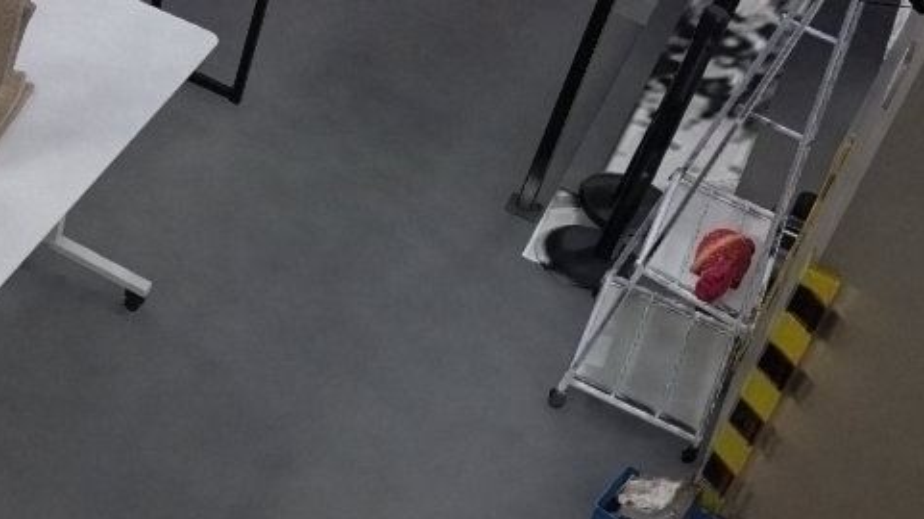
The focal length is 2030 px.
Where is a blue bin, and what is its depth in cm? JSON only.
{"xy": [606, 510], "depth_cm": 505.5}
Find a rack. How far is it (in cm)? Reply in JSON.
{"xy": [661, 256], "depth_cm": 520.3}
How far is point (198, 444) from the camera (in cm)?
489.6
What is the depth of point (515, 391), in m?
5.387
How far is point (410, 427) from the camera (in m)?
5.159
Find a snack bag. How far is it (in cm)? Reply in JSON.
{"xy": [709, 279], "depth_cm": 506.5}
